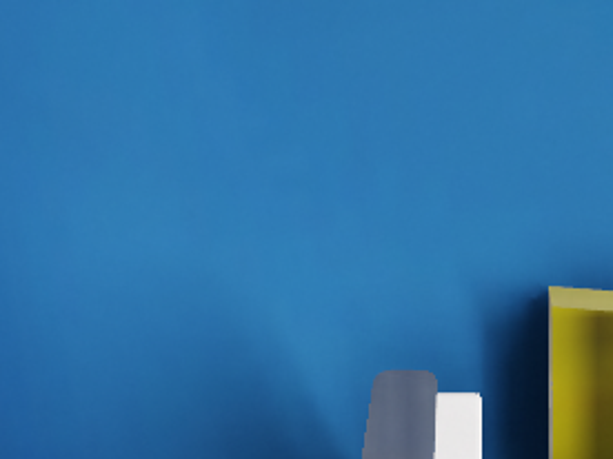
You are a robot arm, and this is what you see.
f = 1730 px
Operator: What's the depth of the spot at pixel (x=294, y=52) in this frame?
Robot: 132 millimetres
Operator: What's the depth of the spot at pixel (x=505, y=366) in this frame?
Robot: 136 millimetres
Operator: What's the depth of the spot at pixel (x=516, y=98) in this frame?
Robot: 131 millimetres
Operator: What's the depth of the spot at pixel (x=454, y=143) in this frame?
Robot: 132 millimetres
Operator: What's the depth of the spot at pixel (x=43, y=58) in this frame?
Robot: 134 millimetres
